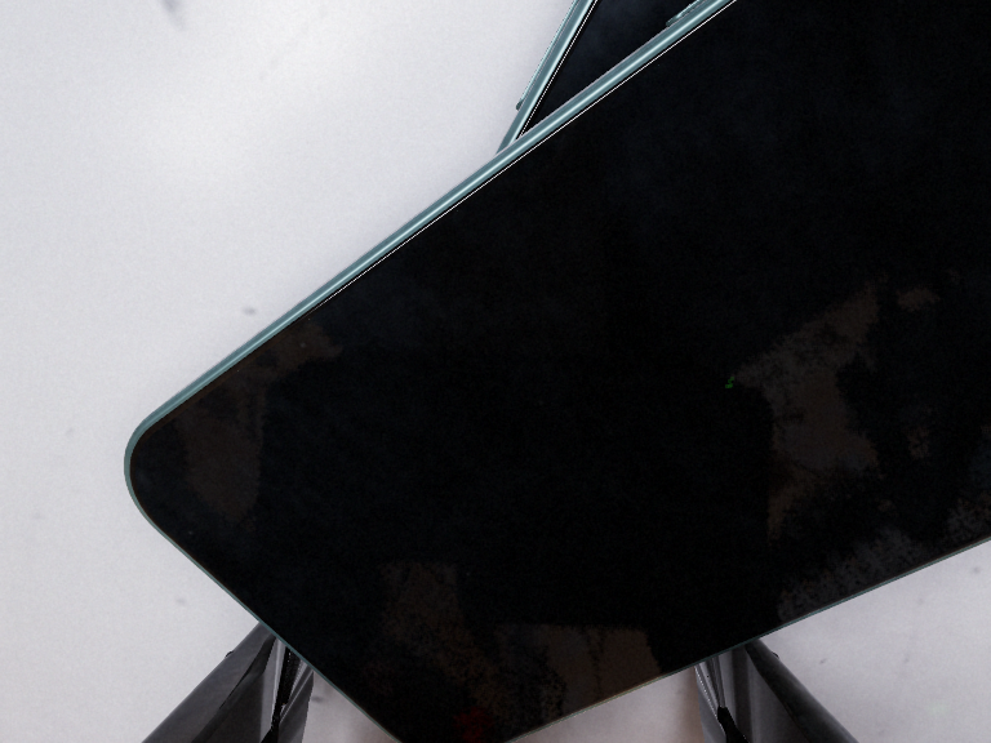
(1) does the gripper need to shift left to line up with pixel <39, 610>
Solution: Yes
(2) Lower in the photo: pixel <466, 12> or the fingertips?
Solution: The fingertips
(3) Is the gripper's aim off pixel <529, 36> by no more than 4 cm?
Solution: No
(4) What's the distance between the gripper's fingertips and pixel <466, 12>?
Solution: 9 cm
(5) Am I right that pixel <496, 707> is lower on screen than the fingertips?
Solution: Yes
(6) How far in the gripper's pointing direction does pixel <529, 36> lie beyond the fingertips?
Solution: 2 cm
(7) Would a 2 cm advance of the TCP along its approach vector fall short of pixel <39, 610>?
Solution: No
